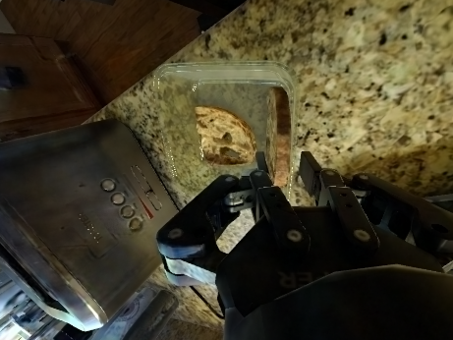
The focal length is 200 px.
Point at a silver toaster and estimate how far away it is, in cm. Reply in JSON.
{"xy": [84, 214], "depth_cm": 25.7}
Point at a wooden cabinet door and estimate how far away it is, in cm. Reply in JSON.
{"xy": [49, 92], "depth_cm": 133.3}
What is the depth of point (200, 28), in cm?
107.8
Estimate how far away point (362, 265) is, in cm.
7.0
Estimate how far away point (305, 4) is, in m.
0.188
